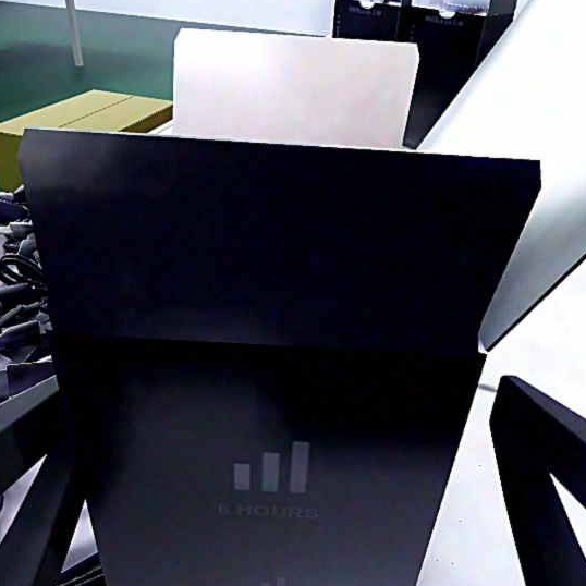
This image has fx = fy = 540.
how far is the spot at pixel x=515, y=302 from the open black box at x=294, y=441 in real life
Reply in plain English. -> The distance from the open black box at x=294, y=441 to the spot at pixel x=515, y=302 is 36 millimeters.
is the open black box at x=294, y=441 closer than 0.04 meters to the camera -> no
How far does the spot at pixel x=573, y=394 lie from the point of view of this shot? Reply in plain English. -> Seen from the camera, the spot at pixel x=573, y=394 lies at a depth of 232 millimeters.
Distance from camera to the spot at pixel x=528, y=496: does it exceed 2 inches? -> yes
